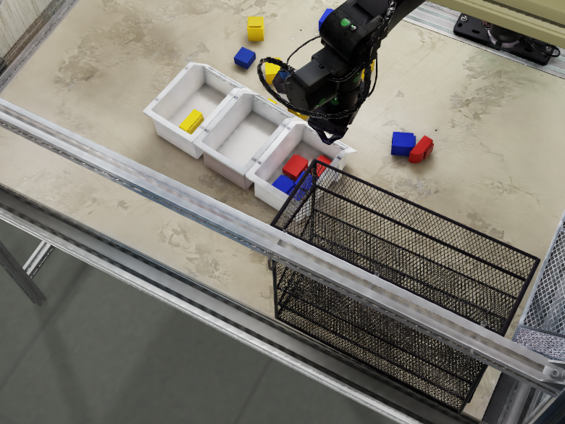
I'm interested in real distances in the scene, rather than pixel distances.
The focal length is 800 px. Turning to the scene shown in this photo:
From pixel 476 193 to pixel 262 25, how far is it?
0.548 metres

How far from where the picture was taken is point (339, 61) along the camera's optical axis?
1209 millimetres

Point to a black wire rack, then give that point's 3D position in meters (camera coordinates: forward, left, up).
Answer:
(519, 298), at (0.969, -0.285, -0.103)

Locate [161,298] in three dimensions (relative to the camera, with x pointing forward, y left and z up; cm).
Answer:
(145.9, 22.0, -15.6)

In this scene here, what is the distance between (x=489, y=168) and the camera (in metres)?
1.491

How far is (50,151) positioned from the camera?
1.552 m

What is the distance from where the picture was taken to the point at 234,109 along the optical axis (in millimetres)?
1502

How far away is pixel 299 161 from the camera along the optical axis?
149.5cm

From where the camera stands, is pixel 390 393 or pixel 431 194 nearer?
pixel 390 393

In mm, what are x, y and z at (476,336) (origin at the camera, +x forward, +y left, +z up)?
(942, -227, -145)

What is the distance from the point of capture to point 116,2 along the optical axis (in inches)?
67.92

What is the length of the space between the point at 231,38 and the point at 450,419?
2.848 ft

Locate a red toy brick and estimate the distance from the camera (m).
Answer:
(422, 146), 1.483 m

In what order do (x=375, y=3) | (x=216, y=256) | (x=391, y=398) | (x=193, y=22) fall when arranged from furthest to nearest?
(x=193, y=22), (x=216, y=256), (x=391, y=398), (x=375, y=3)

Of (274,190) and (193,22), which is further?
(193,22)

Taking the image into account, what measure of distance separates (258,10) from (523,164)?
0.635 m

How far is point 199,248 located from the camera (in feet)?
4.730

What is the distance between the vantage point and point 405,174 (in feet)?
4.900

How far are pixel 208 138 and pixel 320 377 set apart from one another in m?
0.472
